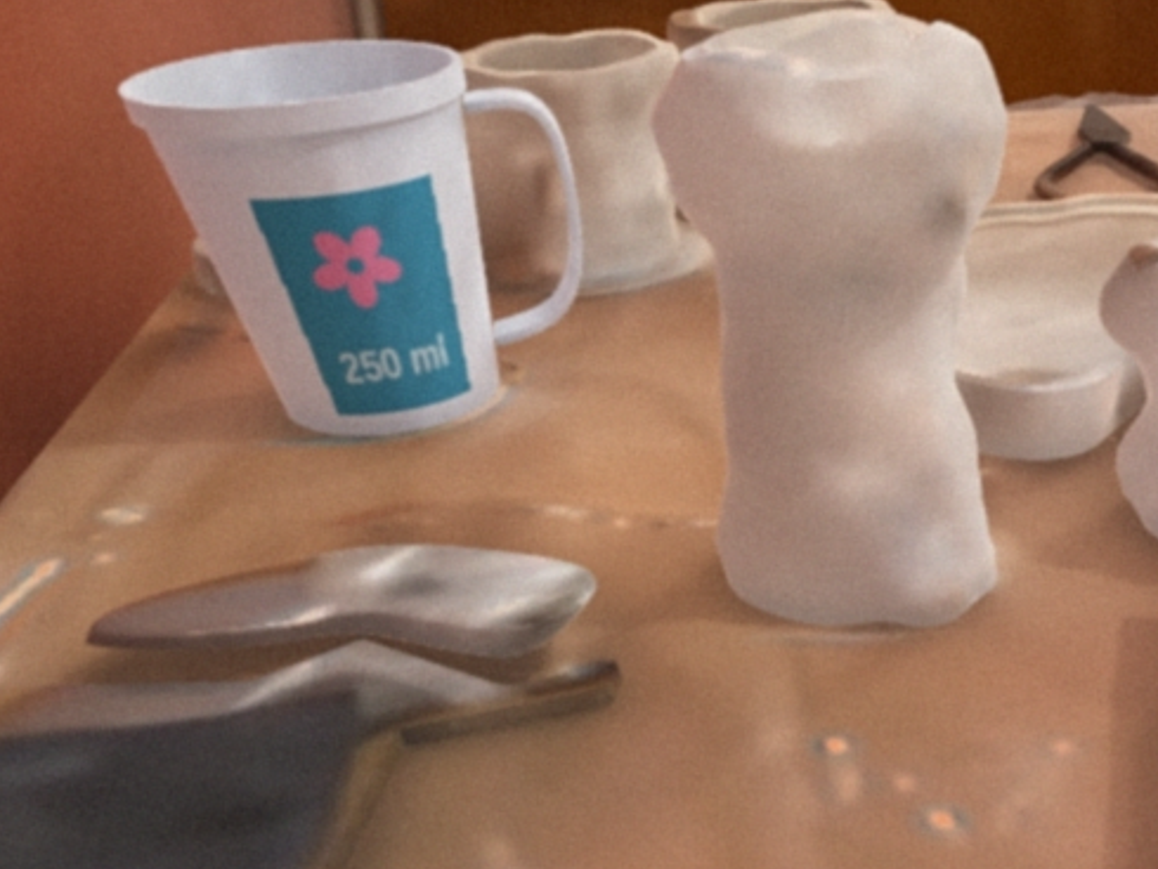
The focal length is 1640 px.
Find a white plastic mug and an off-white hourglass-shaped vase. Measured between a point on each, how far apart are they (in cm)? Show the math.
White plastic mug: pixel (306, 185), depth: about 38.9 cm
Off-white hourglass-shaped vase: pixel (863, 282), depth: about 29.7 cm
Difference across the image: about 12.8 cm
Depth difference = 38.9 - 29.7 = 9.2 cm
Total distance = sqrt(difference across the image^2 + depth difference^2) = sqrt(12.8^2 + 9.2^2) = 15.8 cm
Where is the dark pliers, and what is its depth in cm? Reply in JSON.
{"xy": [1109, 133], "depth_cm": 65.2}
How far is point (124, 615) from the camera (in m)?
0.314
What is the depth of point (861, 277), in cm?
29.7
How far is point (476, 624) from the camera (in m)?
0.306
